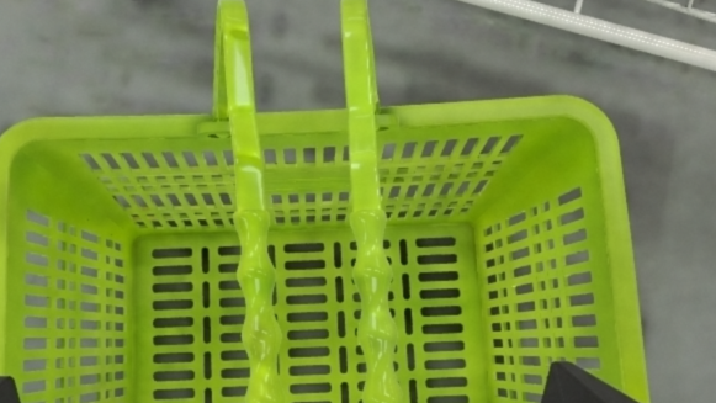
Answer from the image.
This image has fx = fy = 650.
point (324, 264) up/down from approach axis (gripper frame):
20.8 cm down.
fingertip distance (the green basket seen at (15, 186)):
30.0 cm.
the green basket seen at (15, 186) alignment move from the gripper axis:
15.3 cm left / 7.9 cm down.
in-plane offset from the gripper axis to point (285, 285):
0.7 cm left / 21.8 cm down.
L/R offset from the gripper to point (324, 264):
2.5 cm right.
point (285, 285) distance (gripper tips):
41.2 cm.
